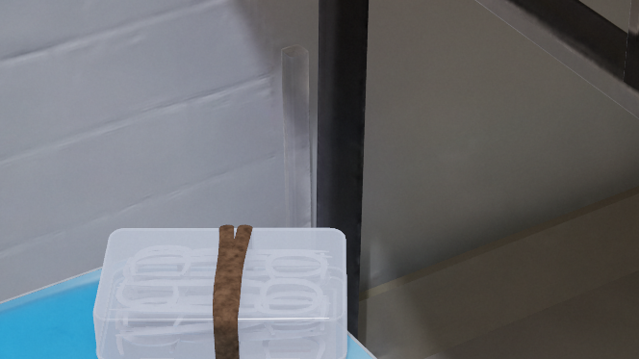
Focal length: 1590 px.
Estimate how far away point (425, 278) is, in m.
1.344
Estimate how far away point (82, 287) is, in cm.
58.9
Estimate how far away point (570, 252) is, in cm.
143.0
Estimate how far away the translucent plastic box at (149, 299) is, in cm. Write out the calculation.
Physical size ≈ 3.9 cm
Opposite edges: (96, 299), (212, 299)
Size in the image = 212 - 96 = 116 px
Depth = focal length × physical size / size in the image = 1590 × 3.9 / 116 = 53.5 cm
